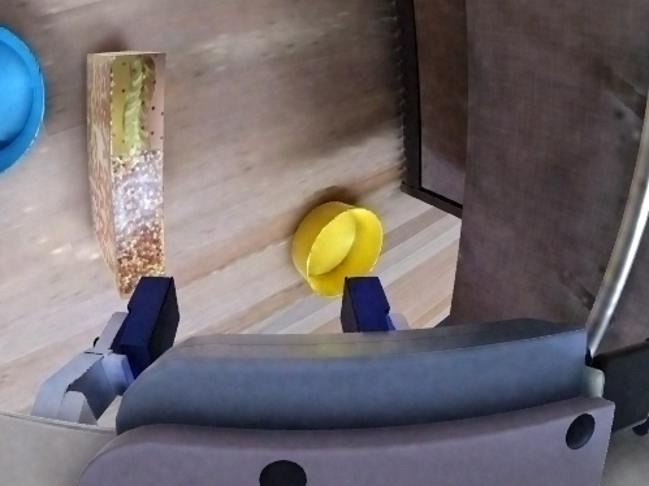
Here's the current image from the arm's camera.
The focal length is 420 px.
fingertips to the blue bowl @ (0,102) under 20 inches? Yes
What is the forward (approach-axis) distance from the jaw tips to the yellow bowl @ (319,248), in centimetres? 32.7 centimetres
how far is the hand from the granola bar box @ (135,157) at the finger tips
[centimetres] 14.1 centimetres
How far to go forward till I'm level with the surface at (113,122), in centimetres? 11.3 centimetres
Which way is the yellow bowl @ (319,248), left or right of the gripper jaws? Right
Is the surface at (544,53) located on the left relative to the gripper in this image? No
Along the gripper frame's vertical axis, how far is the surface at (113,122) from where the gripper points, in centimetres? 3.5 centimetres up
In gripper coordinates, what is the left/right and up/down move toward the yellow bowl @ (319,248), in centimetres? 6.3 centimetres to the right, 18.6 centimetres down
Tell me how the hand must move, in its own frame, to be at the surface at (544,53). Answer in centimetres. 12.0 centimetres to the right, 8.7 centimetres up, 4.2 centimetres forward
